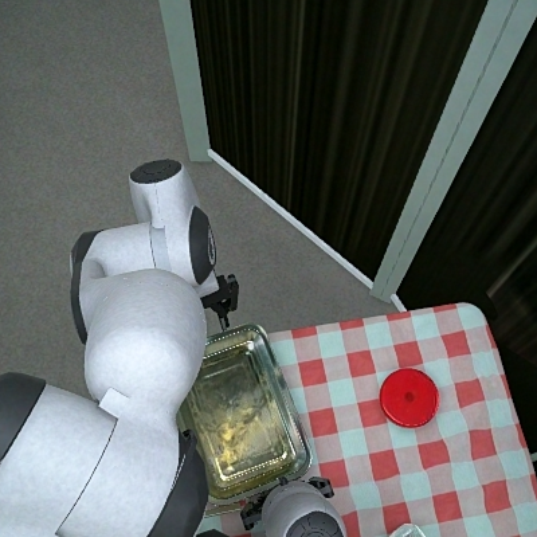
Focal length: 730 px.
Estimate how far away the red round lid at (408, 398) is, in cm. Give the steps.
True size ≈ 9.8 cm
Opposite edges: (408, 367), (408, 428)
Apparent size = 428 - 367 = 61 px
Depth = focal length · true size / apparent size = 730 · 9.8 / 61 = 117.3 cm
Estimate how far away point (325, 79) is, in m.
1.374
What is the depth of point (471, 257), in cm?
143.4
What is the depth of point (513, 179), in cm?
116.3
